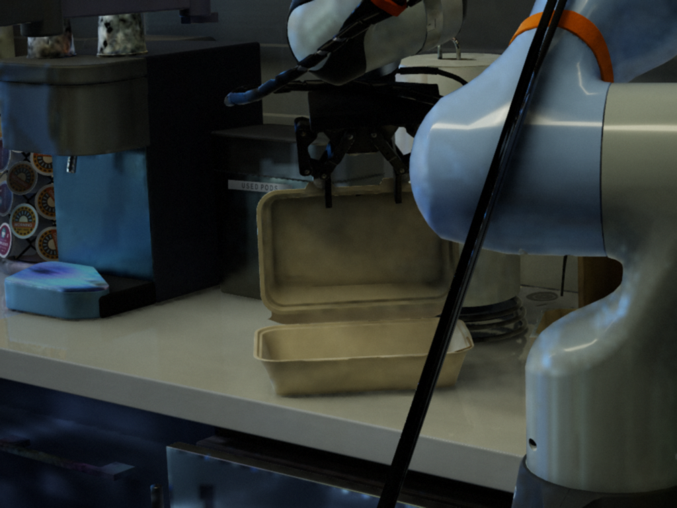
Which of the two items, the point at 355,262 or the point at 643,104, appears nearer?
the point at 643,104

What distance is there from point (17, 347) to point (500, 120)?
44.27 inches

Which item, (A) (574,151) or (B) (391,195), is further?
(B) (391,195)

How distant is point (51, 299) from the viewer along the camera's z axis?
217.7 centimetres

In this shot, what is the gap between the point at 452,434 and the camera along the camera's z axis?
1.645m

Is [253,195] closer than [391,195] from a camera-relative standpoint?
No

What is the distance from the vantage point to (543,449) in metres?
1.083

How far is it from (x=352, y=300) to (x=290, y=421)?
209mm

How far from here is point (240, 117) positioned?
2.315m

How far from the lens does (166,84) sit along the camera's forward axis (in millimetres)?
2199

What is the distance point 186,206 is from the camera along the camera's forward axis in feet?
7.389

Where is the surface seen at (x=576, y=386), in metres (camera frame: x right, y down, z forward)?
(0.148, 0.082, 1.055)

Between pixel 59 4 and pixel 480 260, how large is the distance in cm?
75.4

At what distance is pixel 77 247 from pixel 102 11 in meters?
0.955

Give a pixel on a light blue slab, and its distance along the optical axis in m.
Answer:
[78, 301], 2.160 m

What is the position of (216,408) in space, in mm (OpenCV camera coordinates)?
(-131, 166, 1823)

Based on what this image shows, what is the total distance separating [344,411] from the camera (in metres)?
1.732

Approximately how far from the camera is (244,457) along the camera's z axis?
1773 millimetres
